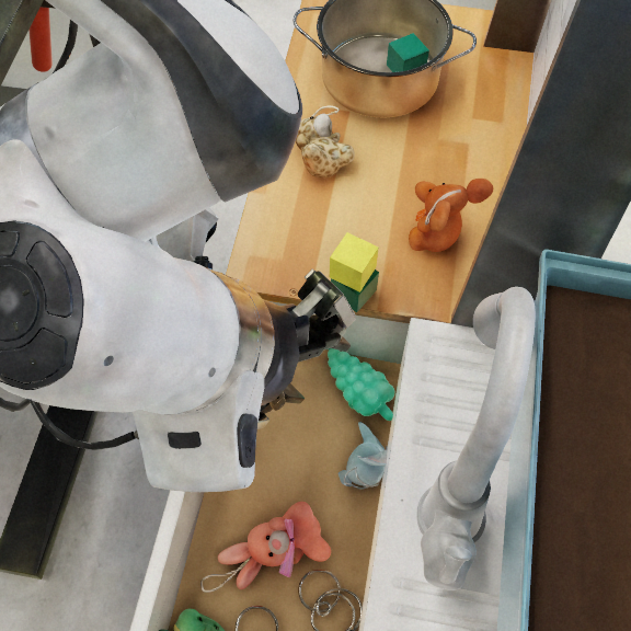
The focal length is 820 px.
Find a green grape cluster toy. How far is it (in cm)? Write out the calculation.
Location: (369, 401)
Endpoints: (349, 405), (370, 365)
Size in the image = √((370 − 349)² + (405 − 365)²) = 45 px
Actual size ≈ 4.1 cm
Depth = focal length × actual size / size in the image = 820 × 4.1 / 45 = 74.7 cm
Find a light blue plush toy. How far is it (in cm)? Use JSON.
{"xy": [371, 455], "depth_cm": 70.1}
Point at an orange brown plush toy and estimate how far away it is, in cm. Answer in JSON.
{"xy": [429, 231], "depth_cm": 70.2}
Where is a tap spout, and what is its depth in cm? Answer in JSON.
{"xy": [495, 425], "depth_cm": 43.7}
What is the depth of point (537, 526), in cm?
45.5
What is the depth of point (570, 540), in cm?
45.2
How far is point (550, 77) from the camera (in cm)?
44.5
